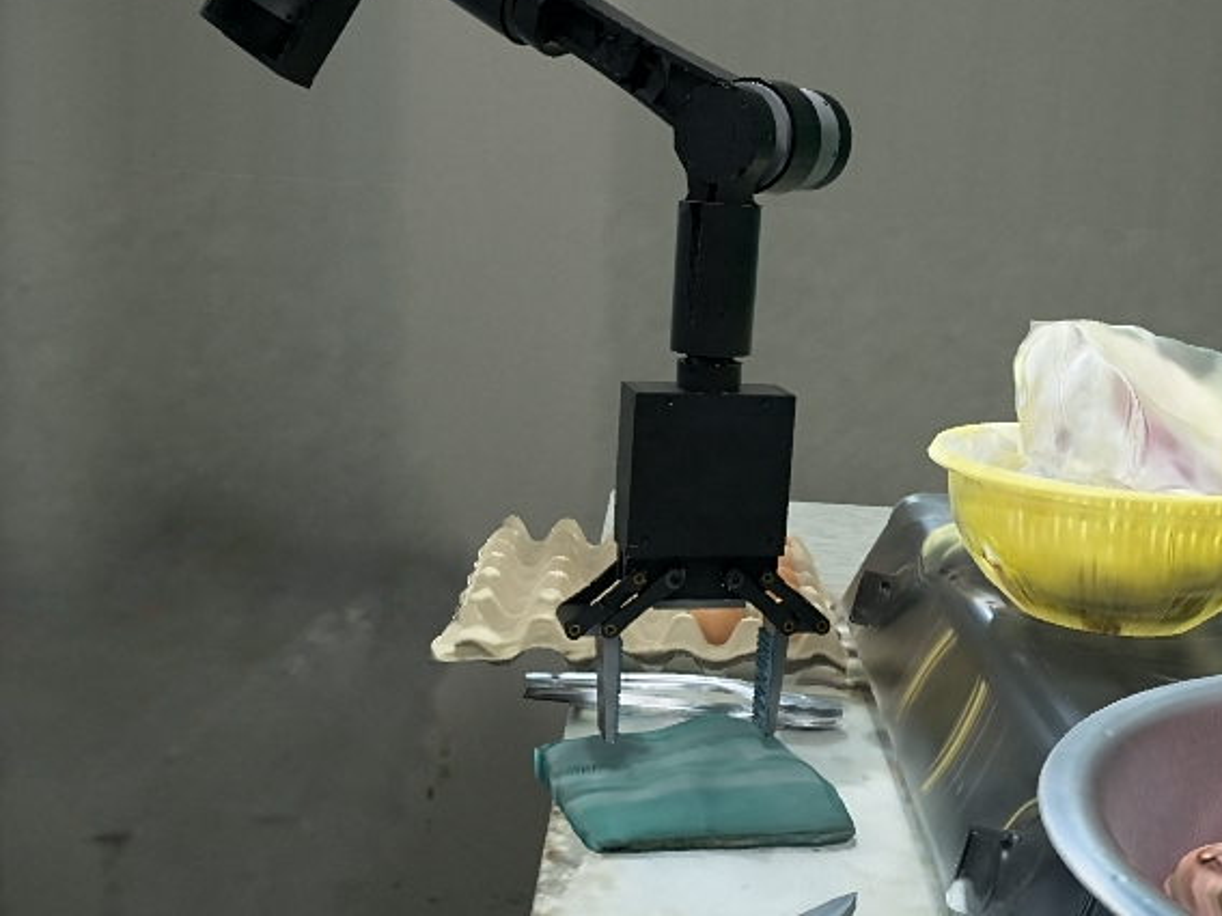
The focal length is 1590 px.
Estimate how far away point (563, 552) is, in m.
1.309
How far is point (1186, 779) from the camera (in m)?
0.568
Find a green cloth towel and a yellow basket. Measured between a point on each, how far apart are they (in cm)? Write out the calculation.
Green cloth towel: pixel (656, 789), depth ≈ 89.4 cm
Yellow basket: pixel (1141, 535), depth ≈ 83.5 cm
Offset in the image plane ≈ 29.5 cm
Depth offset = 89.4 - 83.5 = 5.9 cm
Straight-line distance = sqrt(offset in the image plane^2 + depth offset^2) = sqrt(29.5^2 + 5.9^2) = 30.1 cm
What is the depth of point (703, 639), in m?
1.138
